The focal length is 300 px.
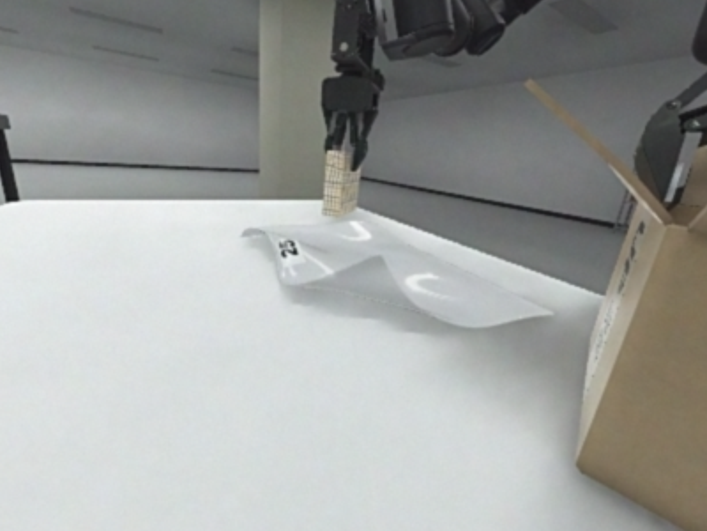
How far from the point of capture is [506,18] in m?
0.567

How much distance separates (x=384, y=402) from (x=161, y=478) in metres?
0.093

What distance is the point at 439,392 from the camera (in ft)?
0.542

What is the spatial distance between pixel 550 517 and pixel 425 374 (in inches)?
2.87

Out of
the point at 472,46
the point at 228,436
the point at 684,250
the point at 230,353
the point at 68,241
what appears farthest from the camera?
the point at 472,46

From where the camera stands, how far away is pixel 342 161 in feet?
1.489

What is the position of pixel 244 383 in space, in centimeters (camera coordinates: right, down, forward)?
(-5.5, 5.8, 15.6)

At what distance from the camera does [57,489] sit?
0.104m

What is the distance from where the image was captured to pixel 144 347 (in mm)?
172

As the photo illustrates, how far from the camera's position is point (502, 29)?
0.557 m

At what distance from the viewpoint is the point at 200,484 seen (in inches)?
4.35

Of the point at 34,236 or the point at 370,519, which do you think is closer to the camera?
the point at 370,519

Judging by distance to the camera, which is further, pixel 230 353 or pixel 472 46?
pixel 472 46

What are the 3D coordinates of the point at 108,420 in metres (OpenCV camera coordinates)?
(-0.102, 0.063, 0.129)

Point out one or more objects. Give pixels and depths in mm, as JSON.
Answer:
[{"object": "translucent plastic packaging", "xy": [446, 285], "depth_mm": 285}, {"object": "beige plaid box", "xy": [340, 200], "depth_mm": 474}]

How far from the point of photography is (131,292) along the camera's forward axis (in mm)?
227

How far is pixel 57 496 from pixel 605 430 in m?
0.190
